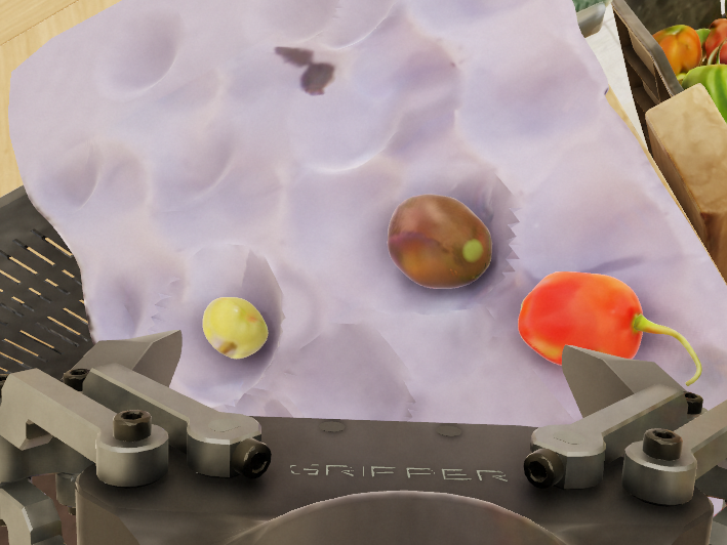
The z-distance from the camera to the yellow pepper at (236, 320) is 0.389 m.
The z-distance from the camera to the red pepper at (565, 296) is 0.303 m.
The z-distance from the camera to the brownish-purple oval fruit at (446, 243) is 0.338 m.
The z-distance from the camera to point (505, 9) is 0.391 m.
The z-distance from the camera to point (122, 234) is 0.432 m.
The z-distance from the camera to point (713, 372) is 0.296 m.
